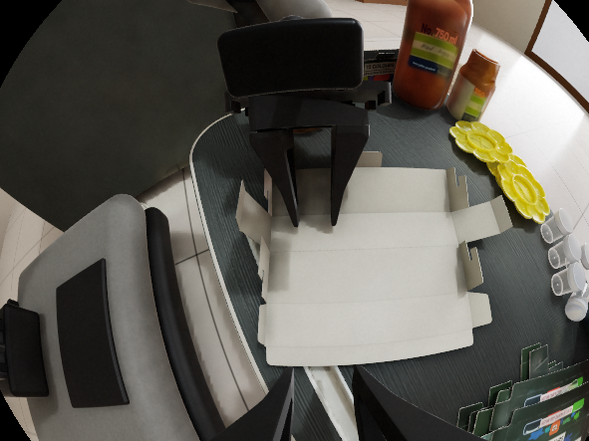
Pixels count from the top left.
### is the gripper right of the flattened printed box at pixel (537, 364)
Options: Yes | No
No

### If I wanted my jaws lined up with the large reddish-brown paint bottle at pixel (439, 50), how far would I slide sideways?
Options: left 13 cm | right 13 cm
right 13 cm

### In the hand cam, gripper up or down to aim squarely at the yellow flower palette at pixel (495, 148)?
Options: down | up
up

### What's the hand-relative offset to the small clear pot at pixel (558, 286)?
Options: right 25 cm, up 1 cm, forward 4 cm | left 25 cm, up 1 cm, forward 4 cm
right 25 cm, up 1 cm, forward 4 cm

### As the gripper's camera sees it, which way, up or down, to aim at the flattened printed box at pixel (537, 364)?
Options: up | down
down

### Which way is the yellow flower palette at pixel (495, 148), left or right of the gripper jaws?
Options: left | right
right

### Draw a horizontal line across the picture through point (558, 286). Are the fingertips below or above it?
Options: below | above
below

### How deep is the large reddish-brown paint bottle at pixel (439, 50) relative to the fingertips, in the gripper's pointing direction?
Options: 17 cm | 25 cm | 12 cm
12 cm

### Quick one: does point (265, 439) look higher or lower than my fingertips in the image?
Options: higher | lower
lower

